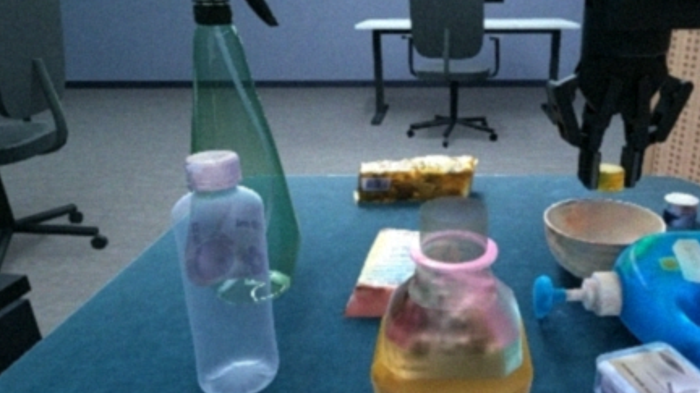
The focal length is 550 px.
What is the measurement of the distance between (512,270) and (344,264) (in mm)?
177

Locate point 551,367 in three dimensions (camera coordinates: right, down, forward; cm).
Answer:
(15.5, 13.2, 39.5)

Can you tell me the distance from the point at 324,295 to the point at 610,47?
338 mm

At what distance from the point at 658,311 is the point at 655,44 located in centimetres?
21.4

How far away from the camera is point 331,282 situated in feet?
1.817

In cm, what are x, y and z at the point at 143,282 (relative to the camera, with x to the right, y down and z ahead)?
(-19.8, 8.6, 59.0)

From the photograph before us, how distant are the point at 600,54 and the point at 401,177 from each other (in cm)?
33.4

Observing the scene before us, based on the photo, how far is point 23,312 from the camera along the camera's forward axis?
0.579 meters

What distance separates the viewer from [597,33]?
42.4 centimetres

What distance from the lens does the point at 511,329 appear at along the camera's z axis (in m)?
0.190

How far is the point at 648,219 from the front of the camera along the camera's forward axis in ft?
1.681

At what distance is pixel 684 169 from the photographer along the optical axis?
1112 millimetres

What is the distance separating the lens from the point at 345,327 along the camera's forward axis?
477mm

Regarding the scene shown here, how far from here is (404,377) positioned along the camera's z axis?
7.63 inches
